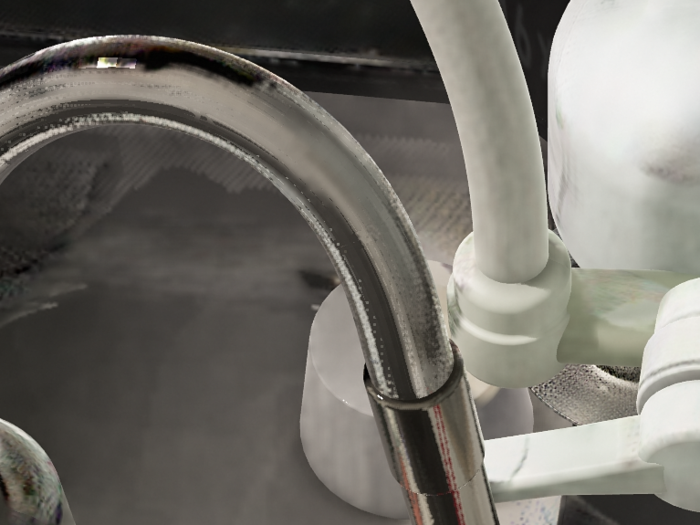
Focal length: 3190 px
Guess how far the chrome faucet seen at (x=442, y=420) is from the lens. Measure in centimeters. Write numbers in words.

fifty-nine centimetres

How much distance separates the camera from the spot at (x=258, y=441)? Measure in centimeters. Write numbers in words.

one hundred eleven centimetres

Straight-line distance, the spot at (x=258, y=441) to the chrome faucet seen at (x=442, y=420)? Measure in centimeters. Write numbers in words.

fifty-three centimetres

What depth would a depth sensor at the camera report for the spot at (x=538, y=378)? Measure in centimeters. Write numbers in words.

eighty-three centimetres

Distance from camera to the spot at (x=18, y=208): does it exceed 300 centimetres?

nope

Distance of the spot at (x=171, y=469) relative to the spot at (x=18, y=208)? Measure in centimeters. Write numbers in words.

twelve centimetres

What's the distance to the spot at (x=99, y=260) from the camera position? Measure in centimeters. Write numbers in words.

one hundred sixteen centimetres

